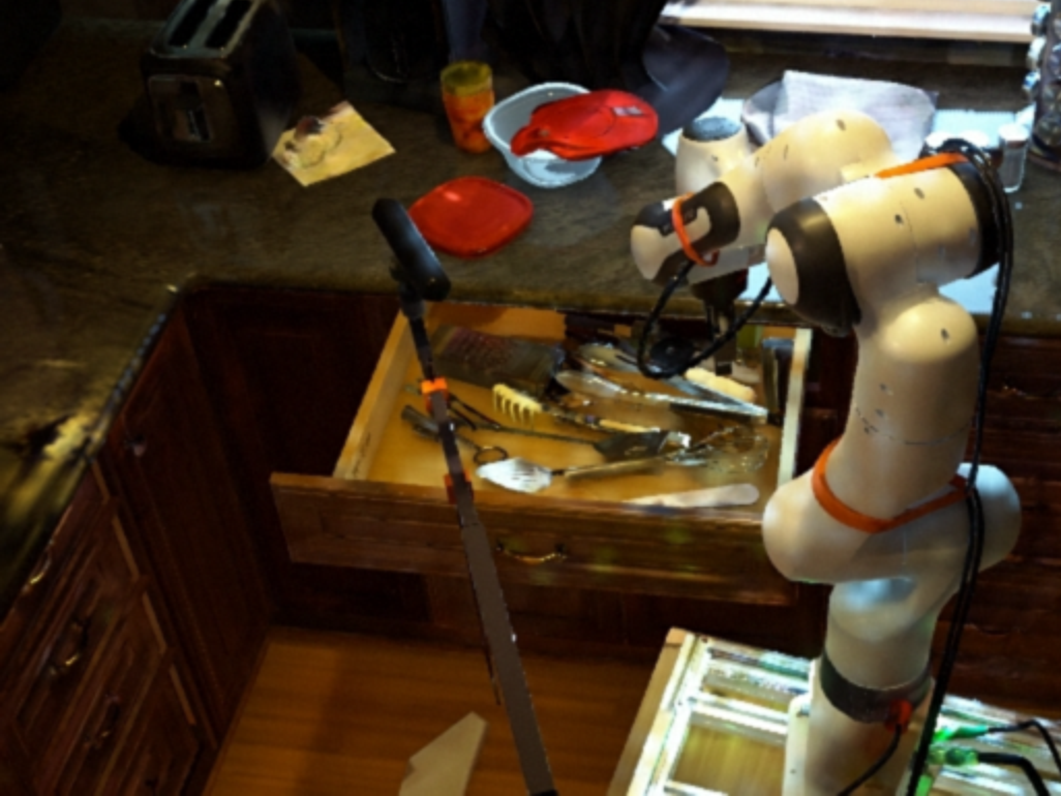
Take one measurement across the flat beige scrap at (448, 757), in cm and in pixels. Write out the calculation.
Actual size ≈ 10.1 cm
Opposite edges: (422, 748), (475, 768)
Size in the image = √((475 - 422)² + (768 - 748)²) = 57 px
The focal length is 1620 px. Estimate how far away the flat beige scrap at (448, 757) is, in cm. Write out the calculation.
Depth = focal length · actual size / size in the image = 1620 · 10.1 / 57 = 287.1 cm
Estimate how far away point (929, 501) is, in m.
1.522
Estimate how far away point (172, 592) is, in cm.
242.5
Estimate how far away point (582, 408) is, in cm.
228.1
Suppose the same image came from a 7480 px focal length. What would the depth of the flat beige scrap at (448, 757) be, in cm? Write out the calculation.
Depth = focal length · actual size / size in the image = 7480 · 10.1 / 57 = 1325.4 cm
